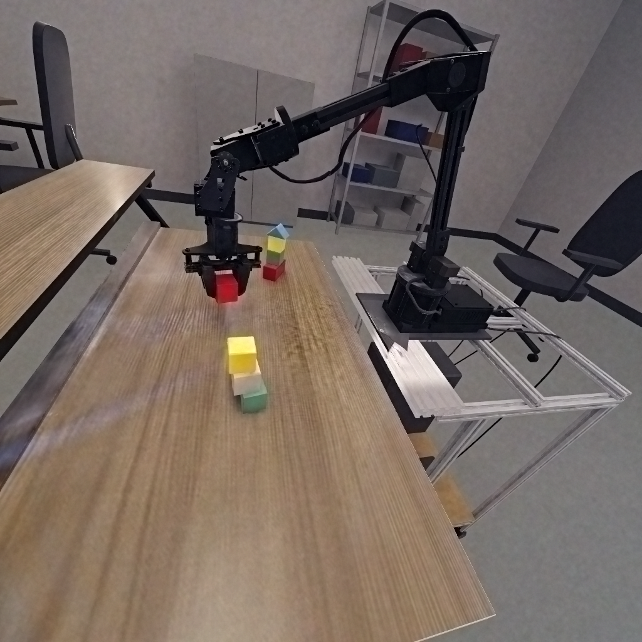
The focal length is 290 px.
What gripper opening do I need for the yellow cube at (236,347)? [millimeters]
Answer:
30
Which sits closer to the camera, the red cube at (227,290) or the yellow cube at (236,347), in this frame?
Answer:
yellow cube
